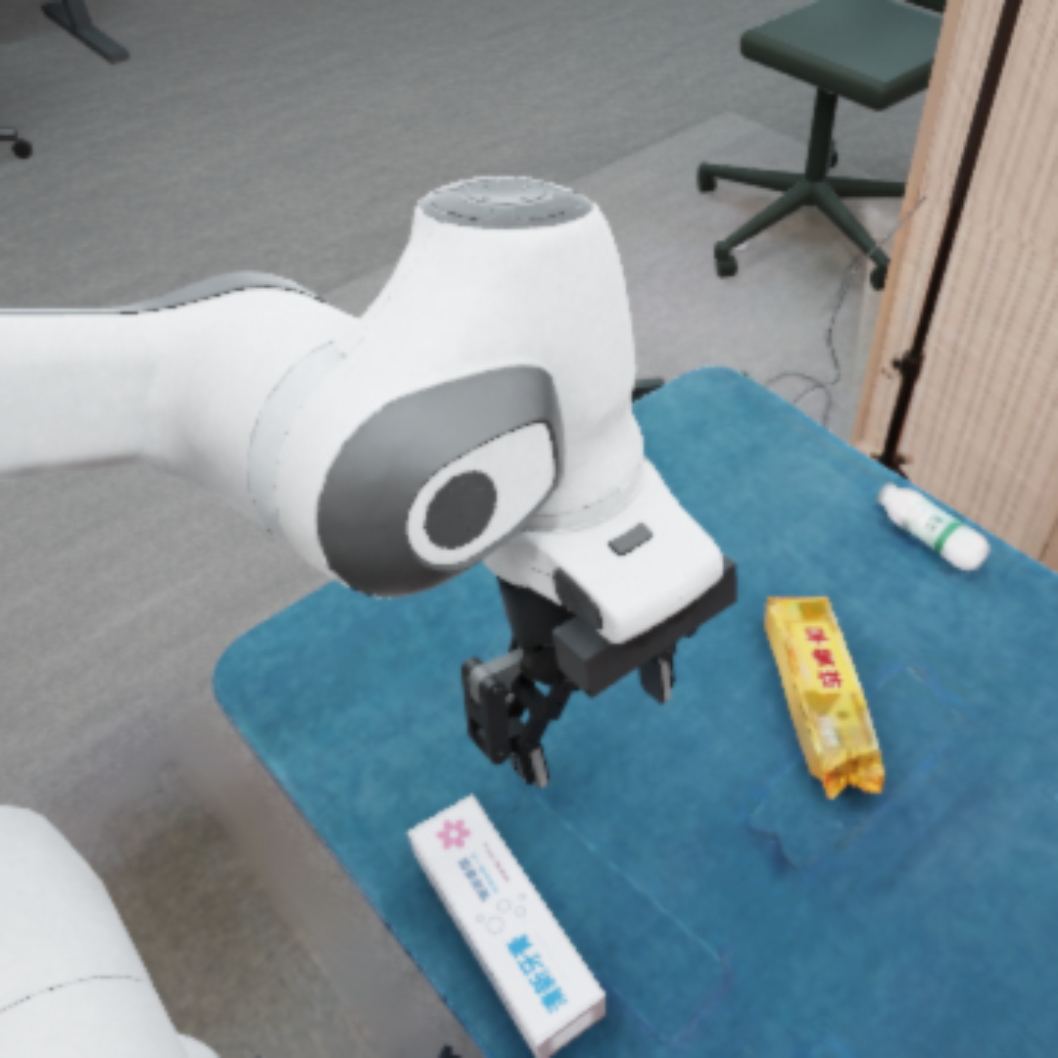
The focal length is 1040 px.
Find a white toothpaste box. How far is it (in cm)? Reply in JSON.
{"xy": [551, 965], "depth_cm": 75.5}
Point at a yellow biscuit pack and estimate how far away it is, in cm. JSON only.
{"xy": [821, 668], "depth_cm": 92.6}
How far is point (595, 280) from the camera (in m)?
0.405
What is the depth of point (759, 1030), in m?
0.760
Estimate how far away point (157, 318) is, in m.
0.416
